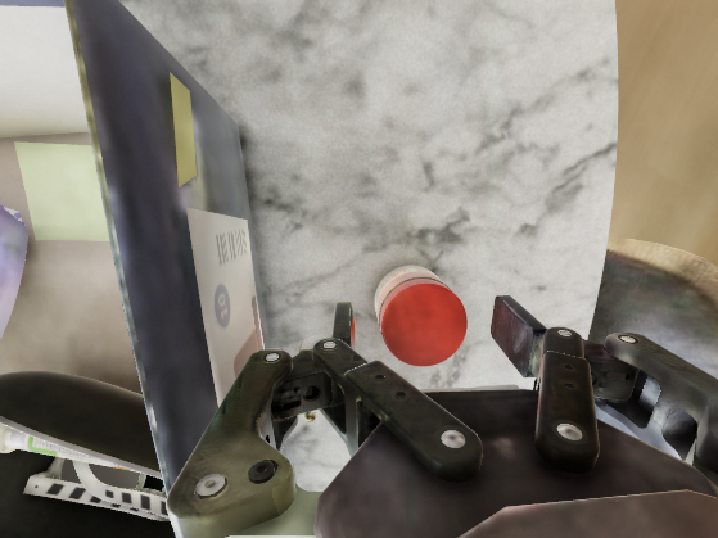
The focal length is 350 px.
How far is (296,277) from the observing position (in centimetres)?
22.0

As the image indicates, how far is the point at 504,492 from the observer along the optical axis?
0.208ft

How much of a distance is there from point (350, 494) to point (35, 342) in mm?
249

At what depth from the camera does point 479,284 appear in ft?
0.734

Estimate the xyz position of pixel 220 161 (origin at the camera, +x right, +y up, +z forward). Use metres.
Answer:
(-0.063, 0.047, 0.169)

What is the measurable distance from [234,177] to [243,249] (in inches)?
1.47

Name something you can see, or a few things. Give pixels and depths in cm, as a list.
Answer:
- small red lidded jar (406,276): 18.9 cm

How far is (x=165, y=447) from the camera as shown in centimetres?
9.6

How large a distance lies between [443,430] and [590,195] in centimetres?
20.8

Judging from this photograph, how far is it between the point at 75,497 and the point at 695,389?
0.938 ft

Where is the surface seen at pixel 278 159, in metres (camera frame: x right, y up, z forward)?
(-0.046, 0.060, 0.211)

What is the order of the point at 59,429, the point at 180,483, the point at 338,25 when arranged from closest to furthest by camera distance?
the point at 180,483 < the point at 59,429 < the point at 338,25

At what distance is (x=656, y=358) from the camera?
0.101 meters

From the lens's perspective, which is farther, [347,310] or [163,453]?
[347,310]

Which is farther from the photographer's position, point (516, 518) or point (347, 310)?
point (347, 310)

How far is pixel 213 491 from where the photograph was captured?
0.064 metres

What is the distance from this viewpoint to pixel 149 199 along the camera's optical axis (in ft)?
0.355

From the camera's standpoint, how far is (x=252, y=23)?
202 millimetres
